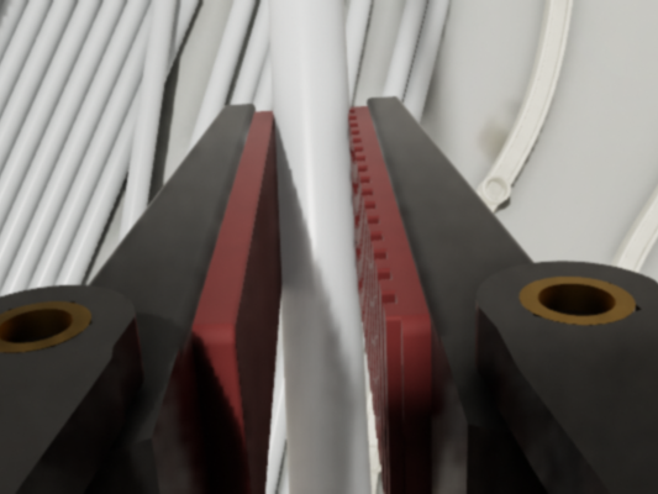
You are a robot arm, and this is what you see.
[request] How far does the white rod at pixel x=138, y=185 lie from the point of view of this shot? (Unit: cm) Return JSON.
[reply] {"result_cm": 39.9}
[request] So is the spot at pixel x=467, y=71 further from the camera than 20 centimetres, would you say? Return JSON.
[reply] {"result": true}
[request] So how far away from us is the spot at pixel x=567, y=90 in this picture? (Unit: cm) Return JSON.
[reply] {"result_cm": 45.4}
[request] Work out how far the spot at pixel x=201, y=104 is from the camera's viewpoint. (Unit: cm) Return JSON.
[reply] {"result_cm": 42.7}
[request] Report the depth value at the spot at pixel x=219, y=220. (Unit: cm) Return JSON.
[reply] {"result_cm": 7.5}
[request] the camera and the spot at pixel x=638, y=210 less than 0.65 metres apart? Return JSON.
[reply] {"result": true}
